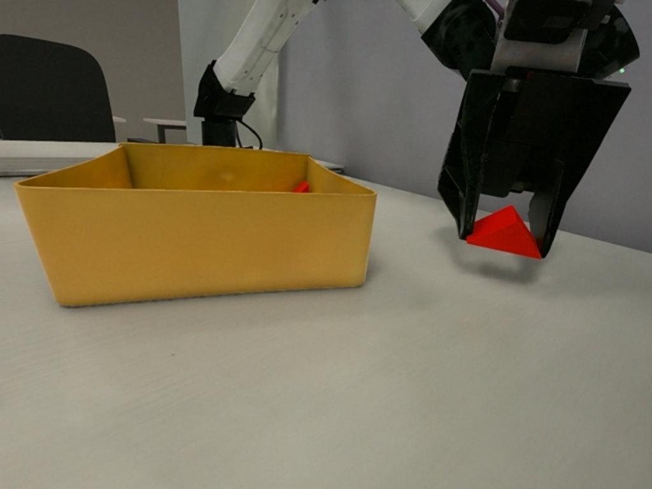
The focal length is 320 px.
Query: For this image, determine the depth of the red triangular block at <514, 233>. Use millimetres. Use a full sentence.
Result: The red triangular block at <514, 233> sits 216mm from the camera.
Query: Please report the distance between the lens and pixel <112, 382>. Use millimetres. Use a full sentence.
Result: The camera is separated from pixel <112, 382> by 125mm.
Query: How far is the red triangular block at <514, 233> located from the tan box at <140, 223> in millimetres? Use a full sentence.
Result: The actual distance between the red triangular block at <514, 233> and the tan box at <140, 223> is close to 224mm.
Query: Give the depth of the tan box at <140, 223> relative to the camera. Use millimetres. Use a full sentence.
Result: The z-distance from the camera to the tan box at <140, 223> is 159mm.
